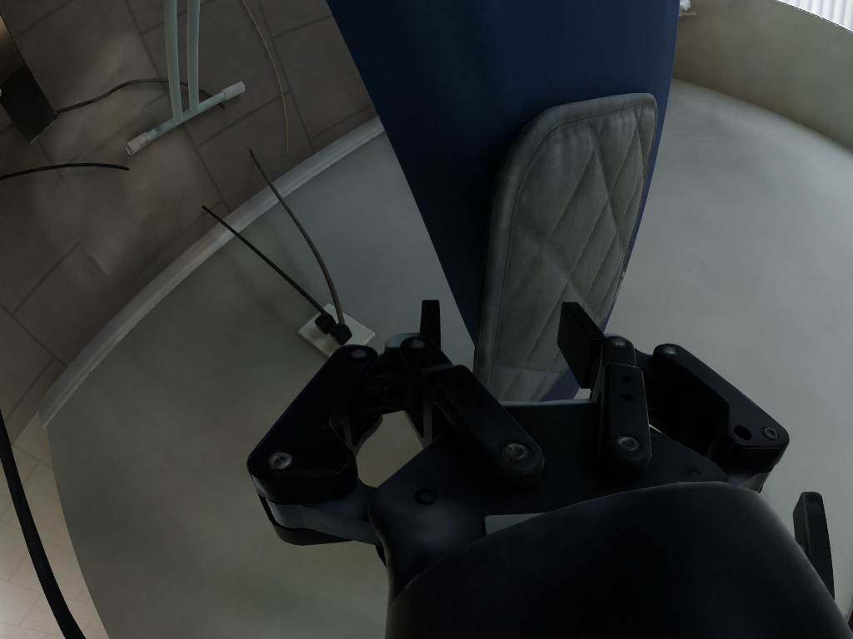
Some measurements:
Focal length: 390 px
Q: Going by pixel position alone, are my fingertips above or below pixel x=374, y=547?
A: above
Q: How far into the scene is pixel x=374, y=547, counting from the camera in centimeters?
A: 39.1
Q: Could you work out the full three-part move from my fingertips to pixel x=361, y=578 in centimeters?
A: left by 10.7, down by 34.7, forward by 5.3
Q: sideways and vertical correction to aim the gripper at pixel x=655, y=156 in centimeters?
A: right by 16.8, up by 8.2
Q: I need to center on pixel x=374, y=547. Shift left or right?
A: left
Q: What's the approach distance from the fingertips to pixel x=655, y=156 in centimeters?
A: 17.2
